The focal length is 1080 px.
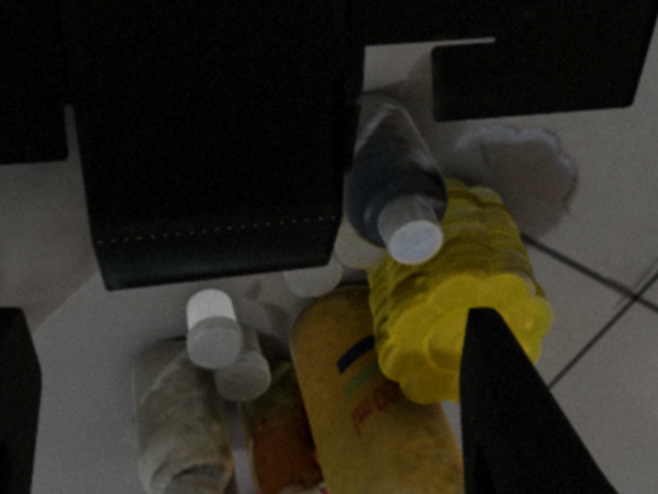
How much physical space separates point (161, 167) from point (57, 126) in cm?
1.3

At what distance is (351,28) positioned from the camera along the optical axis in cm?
13.0

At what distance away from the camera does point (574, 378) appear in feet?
2.247

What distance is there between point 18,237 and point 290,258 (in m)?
0.050

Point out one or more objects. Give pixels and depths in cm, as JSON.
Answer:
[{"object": "small cylindrical container", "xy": [221, 347], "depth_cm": 56.1}]

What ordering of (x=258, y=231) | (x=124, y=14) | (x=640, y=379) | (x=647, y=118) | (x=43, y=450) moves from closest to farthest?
(x=124, y=14), (x=258, y=231), (x=647, y=118), (x=43, y=450), (x=640, y=379)

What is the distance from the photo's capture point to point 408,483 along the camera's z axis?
1.590 ft

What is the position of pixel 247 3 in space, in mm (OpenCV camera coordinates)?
(-9, -27, 121)

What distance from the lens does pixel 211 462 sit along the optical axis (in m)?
0.539

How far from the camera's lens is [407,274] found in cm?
49.4

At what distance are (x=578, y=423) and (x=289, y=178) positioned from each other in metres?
0.613

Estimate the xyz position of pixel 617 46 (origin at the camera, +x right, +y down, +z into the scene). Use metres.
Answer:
(0.036, -0.025, 0.136)

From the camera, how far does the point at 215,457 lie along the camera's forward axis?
54.1 centimetres

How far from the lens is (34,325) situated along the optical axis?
19.0 cm

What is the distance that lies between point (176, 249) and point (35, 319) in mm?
58

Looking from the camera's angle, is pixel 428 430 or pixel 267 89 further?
pixel 428 430

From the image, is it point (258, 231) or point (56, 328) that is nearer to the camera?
point (258, 231)

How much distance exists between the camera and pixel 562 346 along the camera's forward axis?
666mm
